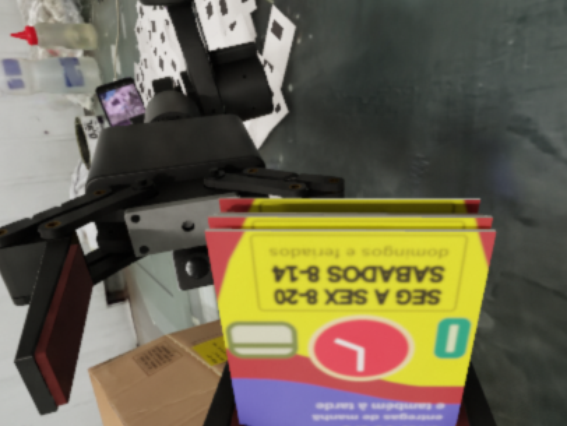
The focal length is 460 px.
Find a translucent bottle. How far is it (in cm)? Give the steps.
Location: (20, 71)
Edges: (42, 59), (42, 93)
Size in pixels = 93 - 59 = 34 px
Real size ~ 7.2 cm
Depth = focal length * real size / size in pixels = 460 * 7.2 / 34 = 97.4 cm
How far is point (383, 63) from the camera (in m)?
0.421
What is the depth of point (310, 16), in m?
0.480
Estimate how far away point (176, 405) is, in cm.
57.6
